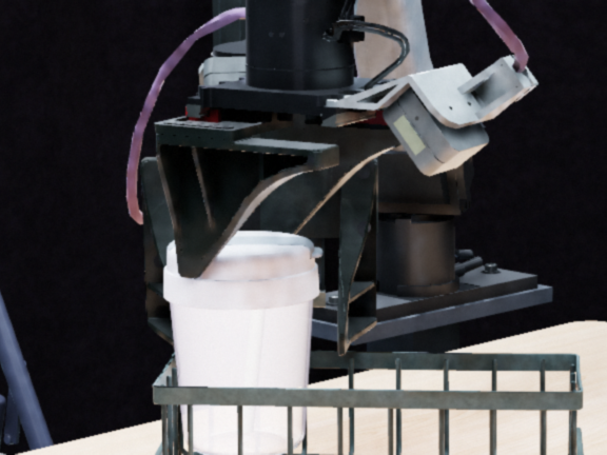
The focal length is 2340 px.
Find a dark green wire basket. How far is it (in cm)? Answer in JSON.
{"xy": [354, 398], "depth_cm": 124.0}
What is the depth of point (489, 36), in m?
3.011
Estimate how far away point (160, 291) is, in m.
1.356
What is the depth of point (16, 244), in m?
2.928
